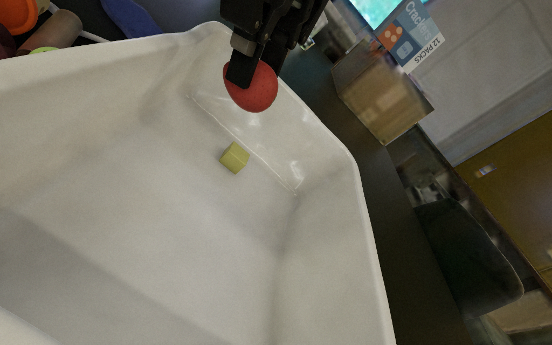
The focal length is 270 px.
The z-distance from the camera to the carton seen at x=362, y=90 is 1311 mm.
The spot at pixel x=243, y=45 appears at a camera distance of 202 mm.
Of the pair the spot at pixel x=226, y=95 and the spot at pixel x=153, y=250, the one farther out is the spot at pixel x=226, y=95.
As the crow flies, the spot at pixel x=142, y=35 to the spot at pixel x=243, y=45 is 236 mm.
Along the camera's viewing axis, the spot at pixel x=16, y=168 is 155 mm out.
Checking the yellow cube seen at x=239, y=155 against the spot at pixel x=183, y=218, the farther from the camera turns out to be the yellow cube seen at x=239, y=155.
